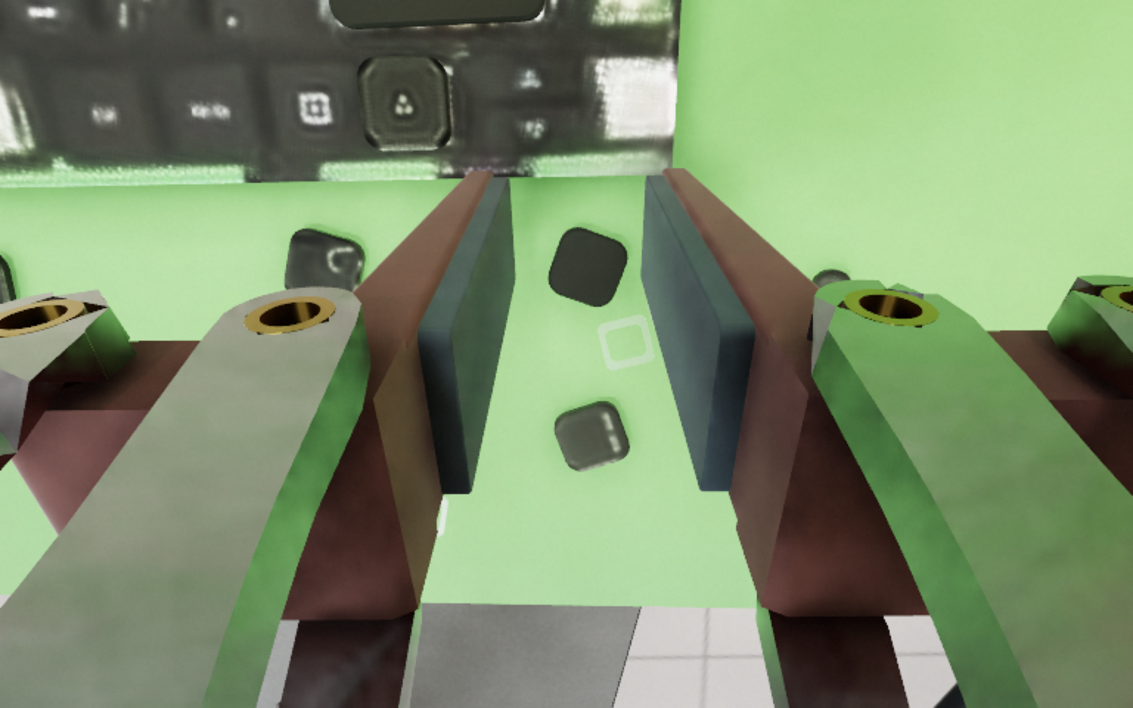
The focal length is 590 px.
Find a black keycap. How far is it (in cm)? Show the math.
Pixel: (576, 258)
Edge pixels: (575, 300), (599, 233)
Size in pixels = √((599 - 575)² + (300 - 233)²) = 71 px
True size ≈ 1.5 cm
Depth = focal length · true size / size in pixels = 590 · 1.5 / 71 = 12.5 cm
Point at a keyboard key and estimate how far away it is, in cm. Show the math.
Pixel: (416, 115)
Edge pixels: (360, 104), (449, 101)
Size in pixels = √((449 - 360)² + (104 - 101)²) = 89 px
True size ≈ 1.7 cm
Depth = focal length · true size / size in pixels = 590 · 1.7 / 89 = 11.3 cm
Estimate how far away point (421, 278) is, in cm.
6.0
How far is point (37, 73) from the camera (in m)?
0.112
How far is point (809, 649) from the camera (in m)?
0.048
